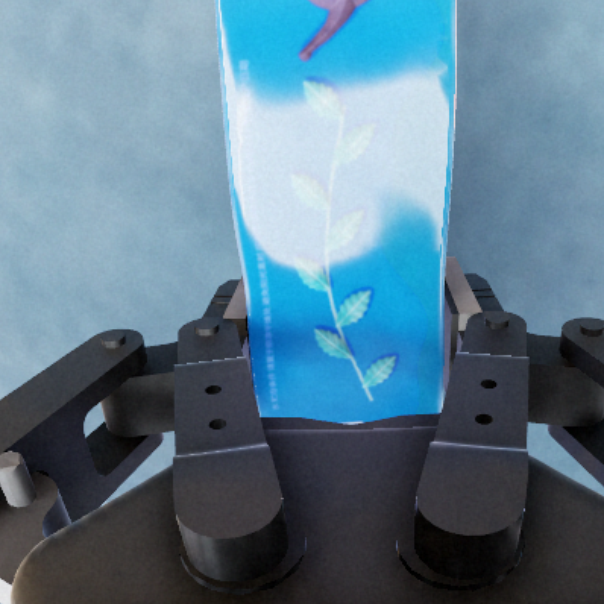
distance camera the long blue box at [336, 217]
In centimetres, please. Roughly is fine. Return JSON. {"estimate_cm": 11}
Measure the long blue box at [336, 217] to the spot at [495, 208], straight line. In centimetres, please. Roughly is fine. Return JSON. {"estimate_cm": 12}
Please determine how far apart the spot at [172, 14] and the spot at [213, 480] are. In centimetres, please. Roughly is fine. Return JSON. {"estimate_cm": 18}
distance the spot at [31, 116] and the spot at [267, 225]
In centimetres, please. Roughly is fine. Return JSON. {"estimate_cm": 16}
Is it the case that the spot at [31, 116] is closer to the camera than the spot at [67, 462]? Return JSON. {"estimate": false}
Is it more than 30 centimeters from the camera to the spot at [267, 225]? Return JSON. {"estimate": false}
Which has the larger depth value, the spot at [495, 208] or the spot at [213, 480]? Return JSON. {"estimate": "spot at [495, 208]"}
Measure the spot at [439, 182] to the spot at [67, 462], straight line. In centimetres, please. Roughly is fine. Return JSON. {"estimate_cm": 9}
